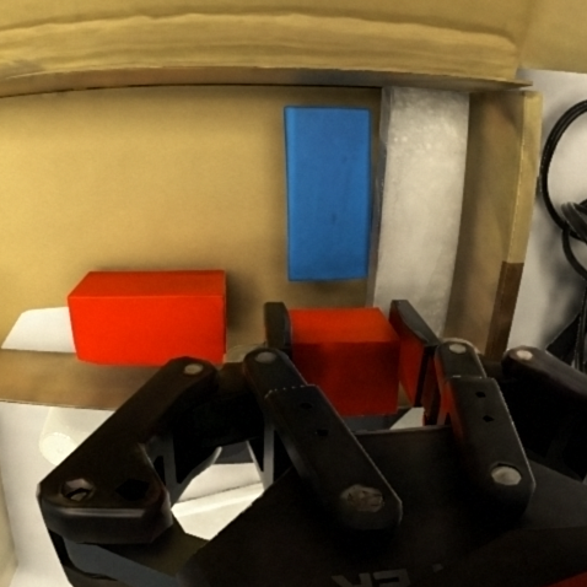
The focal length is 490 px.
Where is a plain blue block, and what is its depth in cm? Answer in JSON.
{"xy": [324, 230], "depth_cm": 16.8}
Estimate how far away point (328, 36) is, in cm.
13.7
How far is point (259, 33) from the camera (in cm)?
13.6
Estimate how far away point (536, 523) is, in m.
0.065
